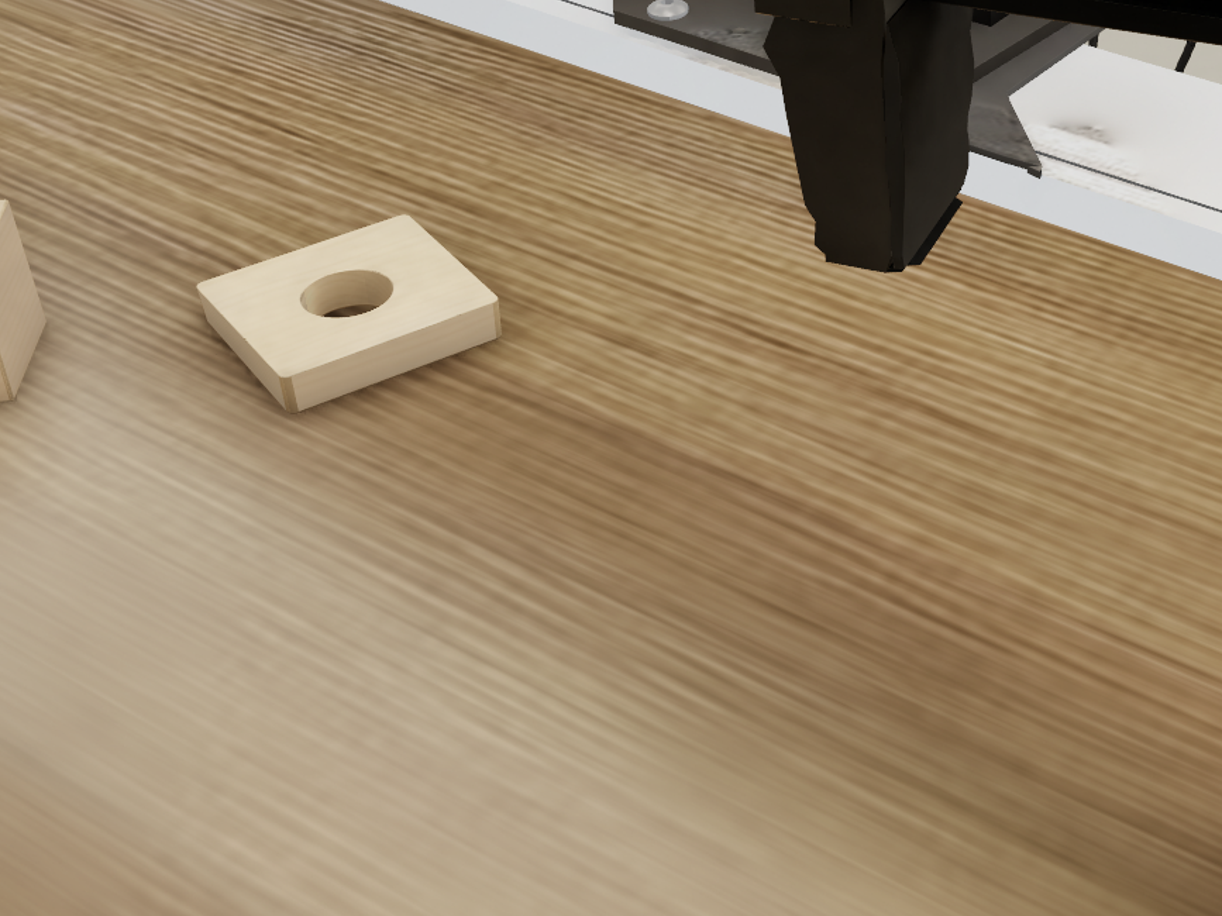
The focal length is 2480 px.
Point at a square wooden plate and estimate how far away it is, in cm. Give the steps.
Location: (281, 330)
Opposite edges: (235, 352), (470, 272)
Size in the image = sqrt((470 - 235)^2 + (352 - 272)^2) = 248 px
Actual size ≈ 4.9 cm
Distance = focal length * actual size / size in the image = 2480 * 4.9 / 248 = 49.0 cm
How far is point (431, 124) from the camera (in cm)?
56.8
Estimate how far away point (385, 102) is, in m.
0.58
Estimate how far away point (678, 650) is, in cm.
41.6
